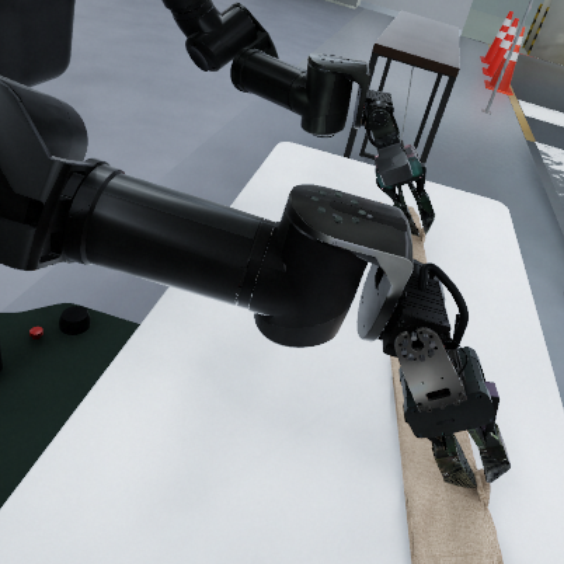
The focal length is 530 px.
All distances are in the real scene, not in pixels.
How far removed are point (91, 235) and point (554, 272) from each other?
269.8 cm

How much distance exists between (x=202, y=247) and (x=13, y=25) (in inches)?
17.65

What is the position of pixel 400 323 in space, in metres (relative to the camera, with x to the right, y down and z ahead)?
(0.092, 0.031, 0.406)

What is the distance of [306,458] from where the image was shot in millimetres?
625

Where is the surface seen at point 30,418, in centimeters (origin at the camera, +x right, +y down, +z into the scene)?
(-49.2, 26.2, 114.7)

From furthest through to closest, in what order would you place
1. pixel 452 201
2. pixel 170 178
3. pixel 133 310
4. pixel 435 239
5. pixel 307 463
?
pixel 170 178 → pixel 133 310 → pixel 452 201 → pixel 435 239 → pixel 307 463

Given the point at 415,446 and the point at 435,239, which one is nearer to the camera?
the point at 415,446

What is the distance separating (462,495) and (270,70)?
0.693 metres

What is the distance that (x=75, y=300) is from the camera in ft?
6.134

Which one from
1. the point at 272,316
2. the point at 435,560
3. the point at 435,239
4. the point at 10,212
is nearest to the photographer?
the point at 10,212

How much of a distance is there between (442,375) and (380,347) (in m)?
0.363

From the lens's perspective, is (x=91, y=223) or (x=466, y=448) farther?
(x=466, y=448)

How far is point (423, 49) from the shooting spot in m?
1.980

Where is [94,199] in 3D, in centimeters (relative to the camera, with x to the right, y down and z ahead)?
(-13.6, -6.2, 39.8)

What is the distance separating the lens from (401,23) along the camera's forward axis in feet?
7.888

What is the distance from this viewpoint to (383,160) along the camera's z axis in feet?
2.639

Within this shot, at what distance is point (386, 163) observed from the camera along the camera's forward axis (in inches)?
31.27

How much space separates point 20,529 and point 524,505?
51.9 cm

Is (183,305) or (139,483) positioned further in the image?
(183,305)

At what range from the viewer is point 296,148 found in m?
1.304

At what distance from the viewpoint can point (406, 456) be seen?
0.632m

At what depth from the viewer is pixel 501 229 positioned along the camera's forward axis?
3.780ft

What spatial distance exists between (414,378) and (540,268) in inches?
99.04
